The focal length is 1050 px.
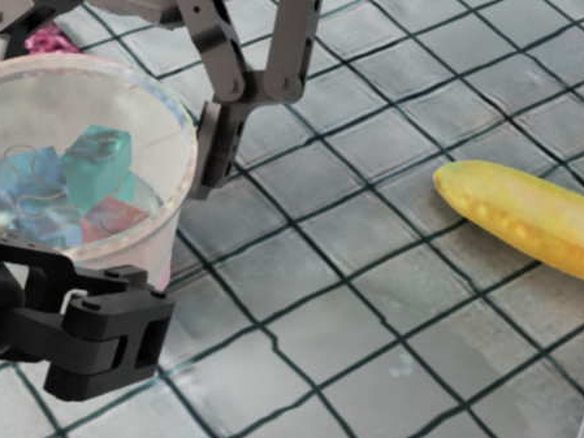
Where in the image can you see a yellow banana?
(556, 220)

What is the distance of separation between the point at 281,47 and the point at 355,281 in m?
0.123

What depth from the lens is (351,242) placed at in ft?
1.589

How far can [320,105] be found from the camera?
0.545 meters

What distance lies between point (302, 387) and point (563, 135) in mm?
217

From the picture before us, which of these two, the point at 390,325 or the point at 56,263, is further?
the point at 390,325

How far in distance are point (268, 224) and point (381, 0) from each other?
0.624 ft

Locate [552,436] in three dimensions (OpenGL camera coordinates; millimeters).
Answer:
(105, -88, -429)

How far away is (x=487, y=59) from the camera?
59.0 cm

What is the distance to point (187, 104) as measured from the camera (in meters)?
0.531

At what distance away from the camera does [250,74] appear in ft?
1.310

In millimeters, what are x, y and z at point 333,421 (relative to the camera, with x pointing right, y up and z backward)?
(17, -81, -418)

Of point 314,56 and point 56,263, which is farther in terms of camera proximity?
point 314,56

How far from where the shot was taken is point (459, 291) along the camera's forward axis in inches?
18.65

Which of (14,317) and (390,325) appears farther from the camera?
(390,325)

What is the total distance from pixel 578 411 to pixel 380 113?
18.6 centimetres

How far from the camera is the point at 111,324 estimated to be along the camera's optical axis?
272 mm

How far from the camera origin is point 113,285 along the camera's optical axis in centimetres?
32.0
